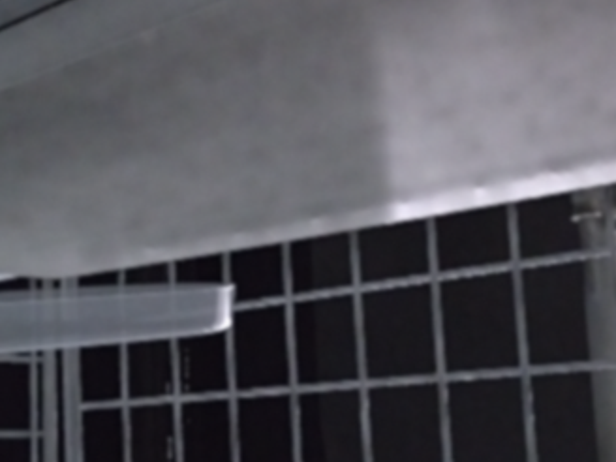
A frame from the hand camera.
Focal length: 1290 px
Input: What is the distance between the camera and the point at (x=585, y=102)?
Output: 8.7 inches
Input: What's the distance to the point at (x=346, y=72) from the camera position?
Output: 7.7 inches
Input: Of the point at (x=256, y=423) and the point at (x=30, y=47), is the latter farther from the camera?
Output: Nope
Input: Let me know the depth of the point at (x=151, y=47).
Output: 7.1 inches
